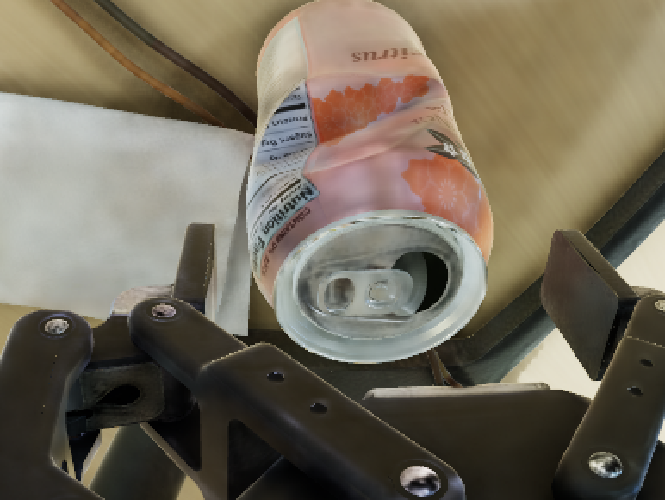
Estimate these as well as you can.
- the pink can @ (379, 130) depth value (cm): 17.0
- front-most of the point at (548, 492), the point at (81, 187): point at (548, 492)
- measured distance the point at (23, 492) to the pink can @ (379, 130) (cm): 12.7
